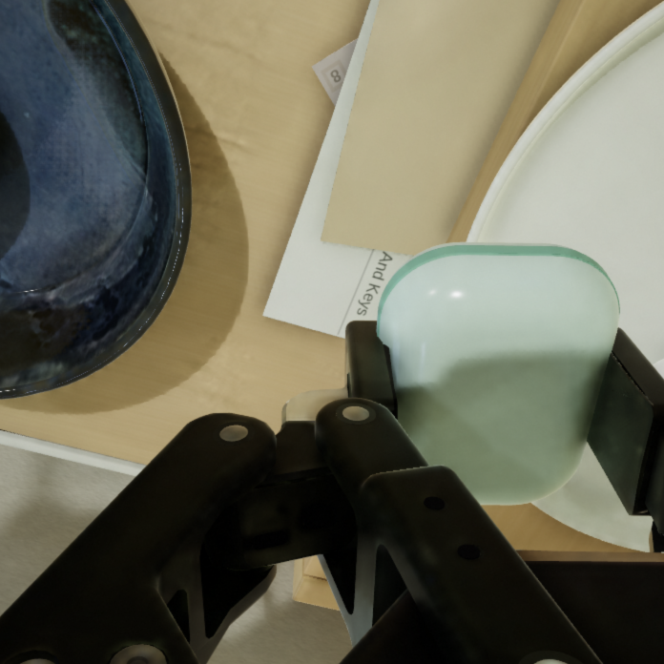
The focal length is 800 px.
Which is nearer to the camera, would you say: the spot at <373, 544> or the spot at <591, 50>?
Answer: Of the two, the spot at <373, 544> and the spot at <591, 50>, the one nearest the camera is the spot at <373, 544>.
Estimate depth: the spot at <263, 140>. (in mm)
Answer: The spot at <263, 140> lies at roughly 314 mm from the camera.
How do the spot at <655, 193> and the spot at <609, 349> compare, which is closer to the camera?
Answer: Of the spot at <655, 193> and the spot at <609, 349>, the lower depth value goes to the spot at <609, 349>.
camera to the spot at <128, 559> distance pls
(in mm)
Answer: Seen from the camera, the spot at <128, 559> lies at a depth of 90 mm.
